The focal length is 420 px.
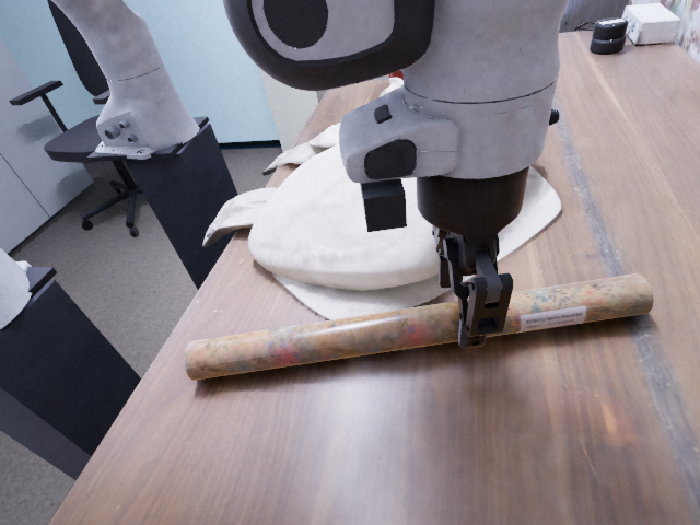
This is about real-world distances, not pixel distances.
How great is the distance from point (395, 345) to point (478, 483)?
0.13 meters

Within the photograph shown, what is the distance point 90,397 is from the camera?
2.119 feet

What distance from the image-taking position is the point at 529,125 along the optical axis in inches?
9.05

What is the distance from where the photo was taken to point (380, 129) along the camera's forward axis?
249mm

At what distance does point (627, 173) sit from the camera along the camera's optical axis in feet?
1.85

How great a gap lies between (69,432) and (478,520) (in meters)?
0.60

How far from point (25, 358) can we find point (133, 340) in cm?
123.5

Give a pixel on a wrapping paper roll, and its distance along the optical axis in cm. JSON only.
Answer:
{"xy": [219, 360], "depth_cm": 39.2}

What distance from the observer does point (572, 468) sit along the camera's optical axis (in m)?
0.31

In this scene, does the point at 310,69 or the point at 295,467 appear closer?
the point at 310,69

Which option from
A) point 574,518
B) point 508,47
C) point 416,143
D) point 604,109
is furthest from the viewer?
point 604,109

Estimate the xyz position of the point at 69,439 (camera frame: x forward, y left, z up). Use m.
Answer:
(0.613, 0.412, -0.259)

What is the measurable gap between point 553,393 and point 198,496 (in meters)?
0.30

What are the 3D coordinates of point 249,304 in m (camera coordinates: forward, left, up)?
(0.487, 0.117, -0.049)

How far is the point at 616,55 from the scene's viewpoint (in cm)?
86.8

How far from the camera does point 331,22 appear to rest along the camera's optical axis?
0.640 ft

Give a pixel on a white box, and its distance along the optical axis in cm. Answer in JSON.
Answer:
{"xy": [642, 20], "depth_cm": 86.1}

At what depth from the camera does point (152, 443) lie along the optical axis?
0.38m

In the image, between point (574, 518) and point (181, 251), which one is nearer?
point (574, 518)

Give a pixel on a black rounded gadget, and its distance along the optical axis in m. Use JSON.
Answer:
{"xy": [604, 30], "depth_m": 0.854}
